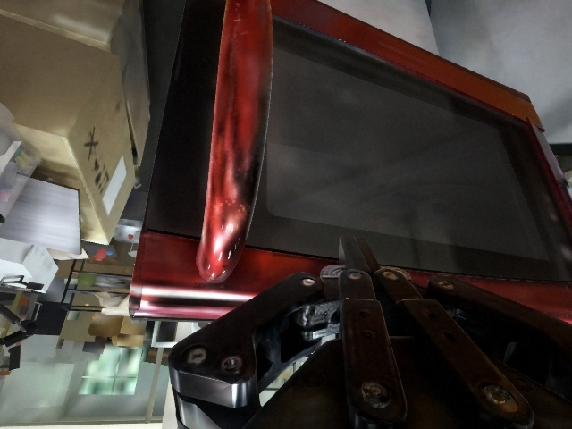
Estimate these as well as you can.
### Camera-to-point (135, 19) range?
About 125.7 centimeters

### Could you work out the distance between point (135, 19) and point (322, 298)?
About 150.8 centimeters

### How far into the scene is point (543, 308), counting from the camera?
About 22.5 centimeters

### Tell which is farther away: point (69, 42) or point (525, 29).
Point (69, 42)

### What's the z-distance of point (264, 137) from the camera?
About 14.1 centimeters

